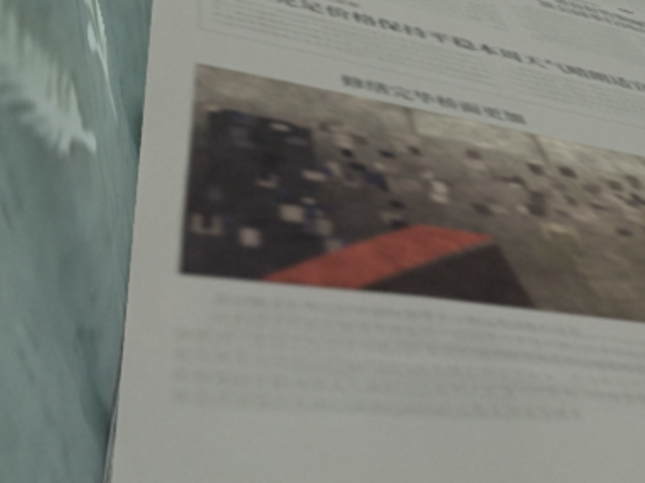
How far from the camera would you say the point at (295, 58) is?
24.0 centimetres.
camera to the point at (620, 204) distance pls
22.1 centimetres.
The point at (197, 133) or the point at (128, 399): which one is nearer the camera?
The point at (128, 399).
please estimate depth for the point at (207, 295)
15.4 centimetres.
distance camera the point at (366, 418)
13.9 centimetres.
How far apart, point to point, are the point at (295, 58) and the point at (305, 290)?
9.8 centimetres.
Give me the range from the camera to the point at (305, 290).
16.1 centimetres.
